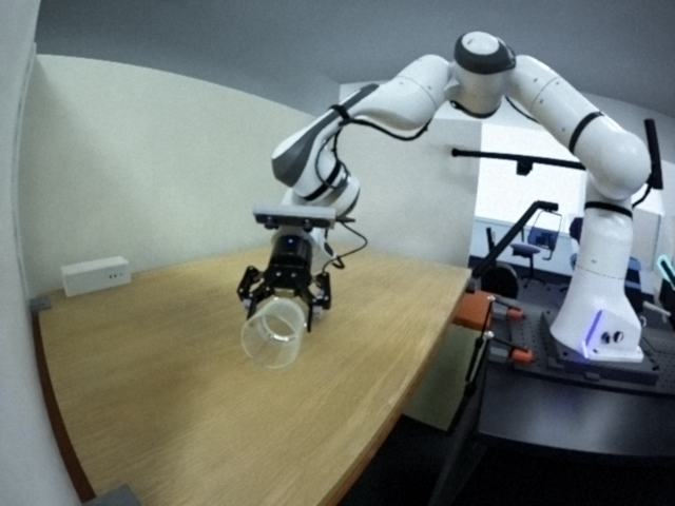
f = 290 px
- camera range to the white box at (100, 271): 52.2 centimeters
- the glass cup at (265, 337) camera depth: 43.8 centimeters
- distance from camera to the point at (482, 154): 84.7 centimeters
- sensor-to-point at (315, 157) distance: 47.4 centimeters
